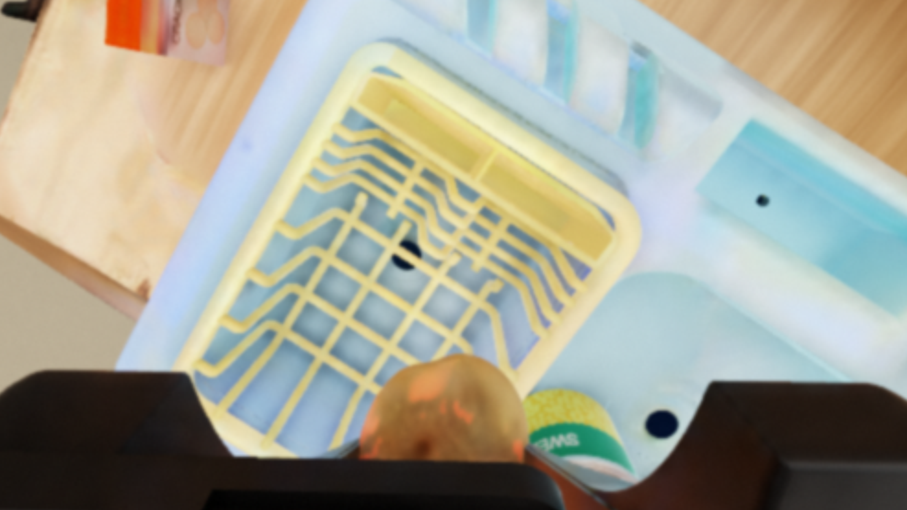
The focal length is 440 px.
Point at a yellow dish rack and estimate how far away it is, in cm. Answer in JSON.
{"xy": [381, 94], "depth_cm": 18.3}
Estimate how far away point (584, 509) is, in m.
0.09
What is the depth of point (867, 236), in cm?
19.4
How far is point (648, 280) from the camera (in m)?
0.23
